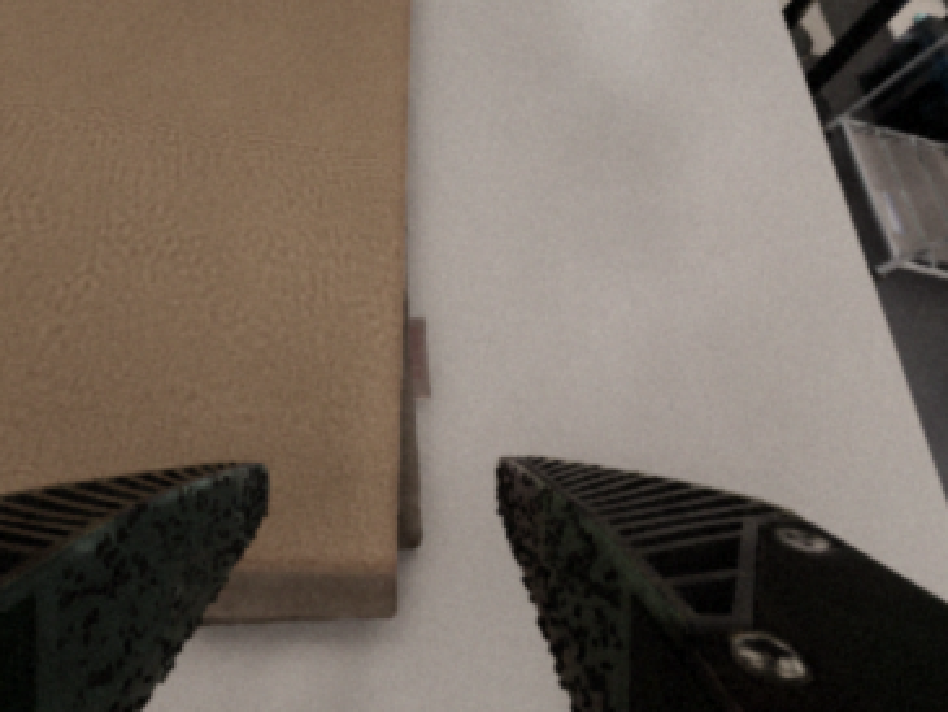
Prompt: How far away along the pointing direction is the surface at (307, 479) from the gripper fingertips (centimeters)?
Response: 3.1 cm.

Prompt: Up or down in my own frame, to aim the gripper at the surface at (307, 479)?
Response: Down.

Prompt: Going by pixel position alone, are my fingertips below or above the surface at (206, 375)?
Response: Below.

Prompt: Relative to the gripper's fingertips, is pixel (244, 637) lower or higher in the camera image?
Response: Lower.

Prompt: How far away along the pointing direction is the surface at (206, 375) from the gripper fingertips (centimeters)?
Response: 3.9 cm.

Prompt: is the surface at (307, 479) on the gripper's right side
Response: No.

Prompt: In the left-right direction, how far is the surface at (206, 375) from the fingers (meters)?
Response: 0.054 m to the left.

